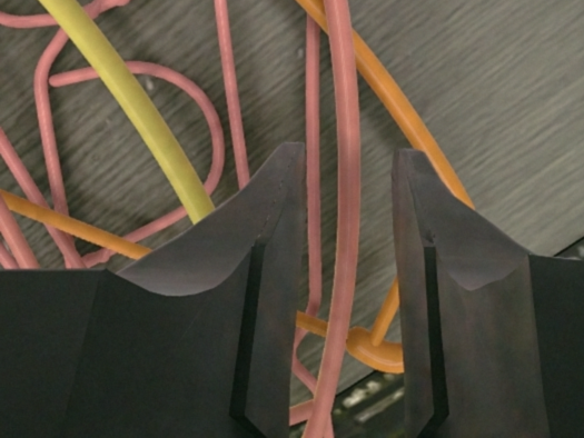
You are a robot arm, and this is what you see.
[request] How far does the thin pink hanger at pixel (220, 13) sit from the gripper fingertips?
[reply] 5.8 centimetres
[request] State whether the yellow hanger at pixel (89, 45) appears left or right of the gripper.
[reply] Left
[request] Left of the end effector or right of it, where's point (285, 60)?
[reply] Left
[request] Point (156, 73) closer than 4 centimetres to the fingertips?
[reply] Nope
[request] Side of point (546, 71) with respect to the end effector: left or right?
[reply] Right
